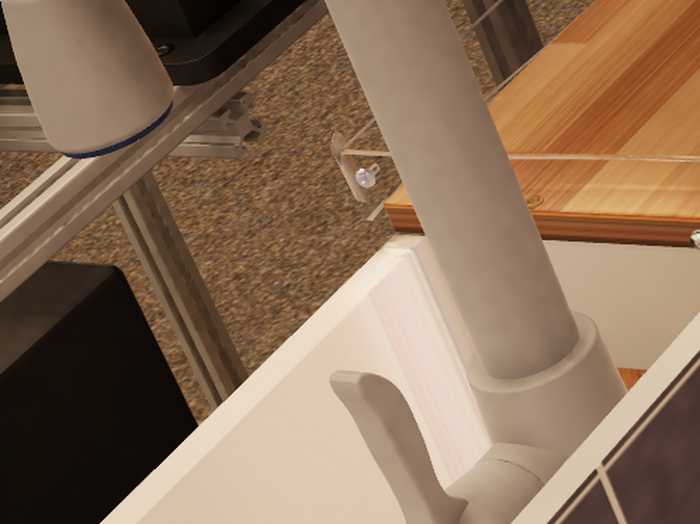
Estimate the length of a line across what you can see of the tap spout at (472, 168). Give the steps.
Physical size ≈ 2.5 cm
Edges: (409, 196), (507, 154)
Size in the image = sqrt((507 - 409)^2 + (196 - 154)^2) = 107 px
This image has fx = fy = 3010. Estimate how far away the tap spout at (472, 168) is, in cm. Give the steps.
Distance = focal length * physical size / size in the image = 3010 * 2.5 / 107 = 70.3 cm
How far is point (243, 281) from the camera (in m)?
2.221
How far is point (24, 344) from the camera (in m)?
1.225
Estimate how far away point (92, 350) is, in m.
1.247
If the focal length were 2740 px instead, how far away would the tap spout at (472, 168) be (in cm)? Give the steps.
Distance = focal length * physical size / size in the image = 2740 * 2.5 / 107 = 64.0 cm
